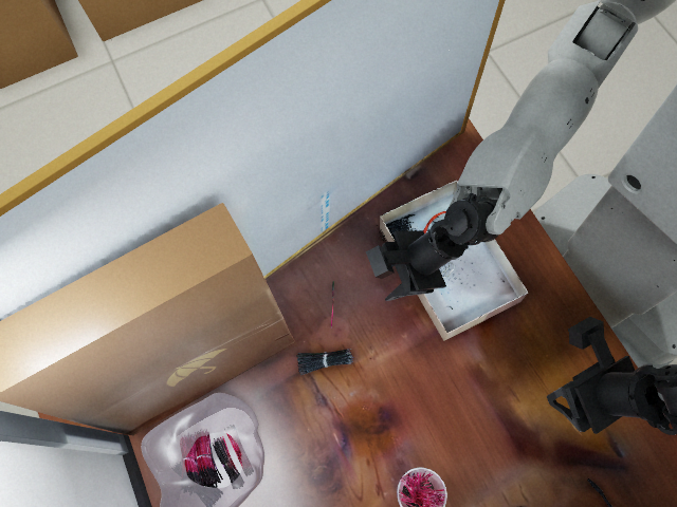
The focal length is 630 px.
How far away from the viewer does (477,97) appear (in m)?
2.16

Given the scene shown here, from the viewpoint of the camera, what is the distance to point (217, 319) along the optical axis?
82.4 centimetres

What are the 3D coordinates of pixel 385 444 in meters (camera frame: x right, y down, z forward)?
(0.078, 0.318, 1.052)

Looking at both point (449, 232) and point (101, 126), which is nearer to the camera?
point (449, 232)

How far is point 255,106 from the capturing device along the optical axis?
70.6cm

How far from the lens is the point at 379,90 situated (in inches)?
34.36

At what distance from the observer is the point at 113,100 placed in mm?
2223

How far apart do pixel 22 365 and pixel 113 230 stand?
0.17 m

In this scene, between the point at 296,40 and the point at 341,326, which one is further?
the point at 341,326

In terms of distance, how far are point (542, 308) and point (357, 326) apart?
1.084 feet

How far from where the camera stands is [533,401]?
3.494 feet

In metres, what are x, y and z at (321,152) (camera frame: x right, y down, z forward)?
(-0.025, -0.145, 0.906)

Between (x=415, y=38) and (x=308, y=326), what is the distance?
1.757 ft

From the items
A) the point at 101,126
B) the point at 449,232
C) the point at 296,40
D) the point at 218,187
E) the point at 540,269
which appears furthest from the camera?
the point at 101,126

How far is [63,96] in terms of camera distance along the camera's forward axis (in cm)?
224.0

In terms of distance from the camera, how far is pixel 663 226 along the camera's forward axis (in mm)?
829

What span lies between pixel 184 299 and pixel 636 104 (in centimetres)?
191.5

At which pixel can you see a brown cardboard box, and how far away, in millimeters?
(144,306), 692 millimeters
